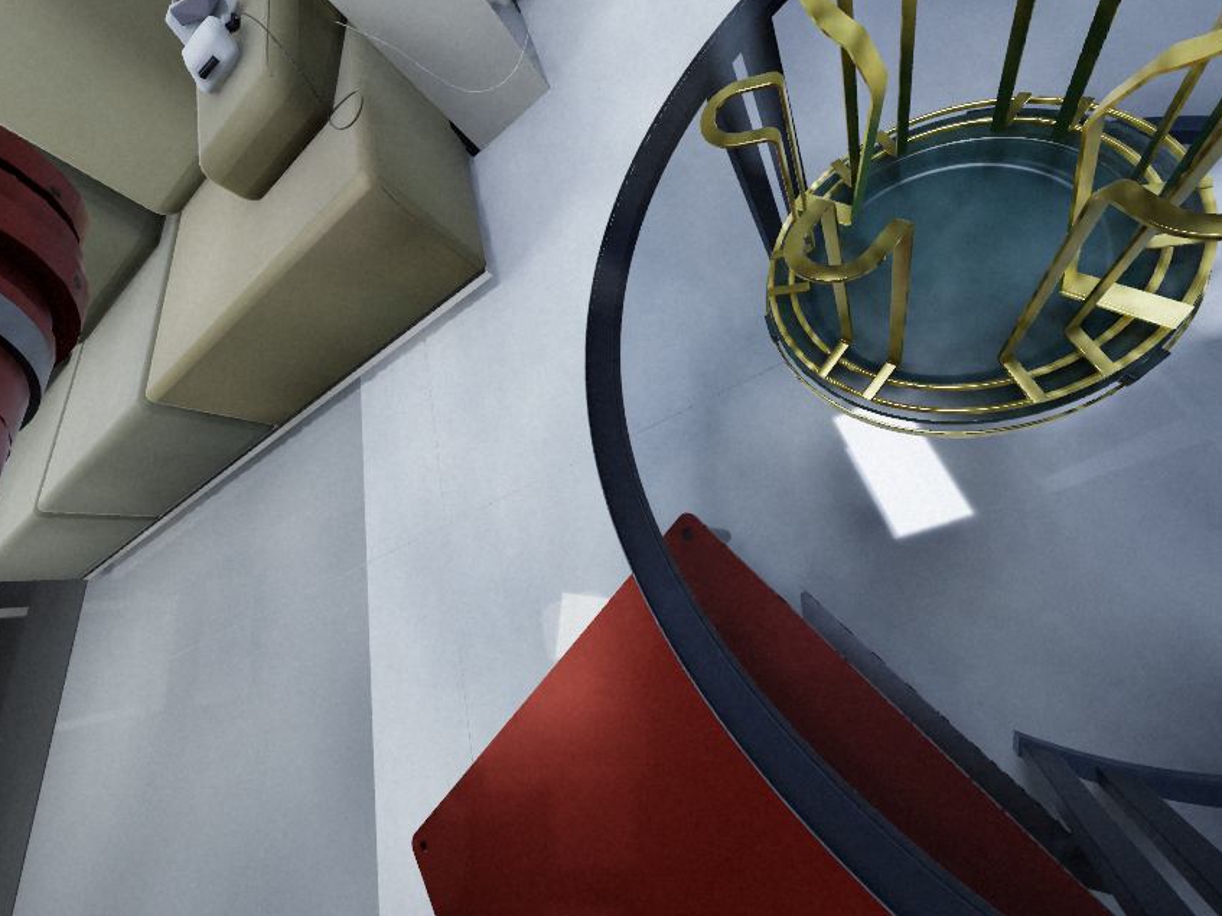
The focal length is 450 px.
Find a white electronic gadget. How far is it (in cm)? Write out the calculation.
Position in the image: (186, 15)
Opposite edges: (184, 46), (240, 20)
Apparent span = √((240 − 184)² + (46 − 20)²) = 62 px
Real span ≈ 13.1 cm
Distance from the camera = focal length × real span / apparent span = 450 × 13.1 / 62 = 95.1 cm
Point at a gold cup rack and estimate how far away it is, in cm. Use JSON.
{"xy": [877, 307], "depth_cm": 27.9}
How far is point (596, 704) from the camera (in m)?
0.494
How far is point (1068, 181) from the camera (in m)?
0.245
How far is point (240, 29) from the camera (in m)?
1.011
